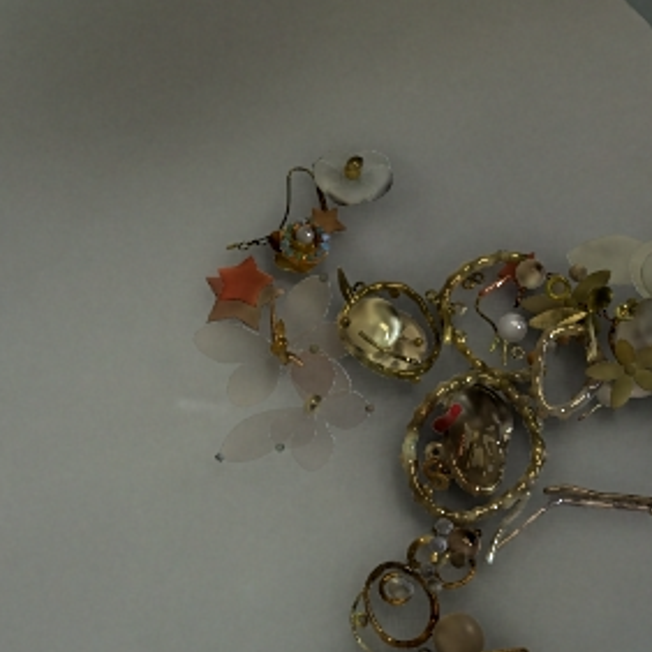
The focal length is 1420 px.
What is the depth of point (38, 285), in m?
0.361
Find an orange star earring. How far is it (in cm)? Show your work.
Position in the image: (236, 283)
Edges: (215, 293), (281, 293)
Size in the image = 281 - 215 = 66 px
Physical size ≈ 1.6 cm
Depth = focal length × physical size / size in the image = 1420 × 1.6 / 66 = 34.4 cm
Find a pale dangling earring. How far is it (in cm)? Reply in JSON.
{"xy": [299, 324], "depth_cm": 34.6}
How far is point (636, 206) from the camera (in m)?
0.358
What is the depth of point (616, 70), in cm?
37.8
